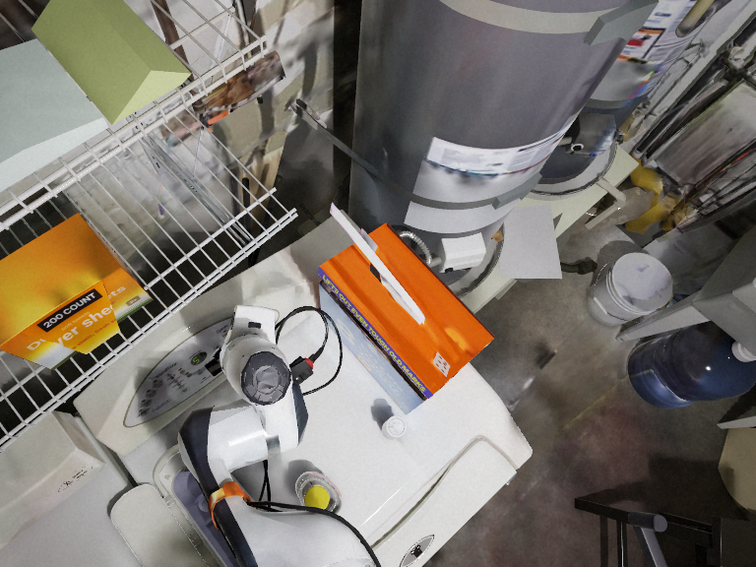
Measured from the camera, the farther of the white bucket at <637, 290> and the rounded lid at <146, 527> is the white bucket.
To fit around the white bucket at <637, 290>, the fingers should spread 22.7 cm.
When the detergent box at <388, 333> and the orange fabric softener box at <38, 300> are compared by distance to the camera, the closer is the orange fabric softener box.
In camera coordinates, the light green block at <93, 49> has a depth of 50.6 cm.
